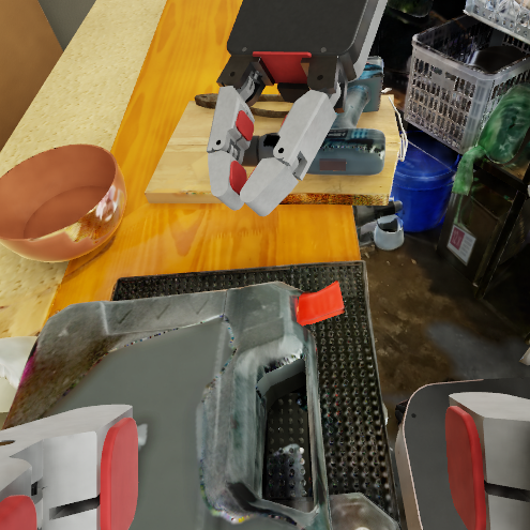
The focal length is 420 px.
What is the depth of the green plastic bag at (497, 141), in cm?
121.0
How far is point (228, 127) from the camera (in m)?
0.42
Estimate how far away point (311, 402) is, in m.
0.30
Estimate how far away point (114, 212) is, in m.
0.54
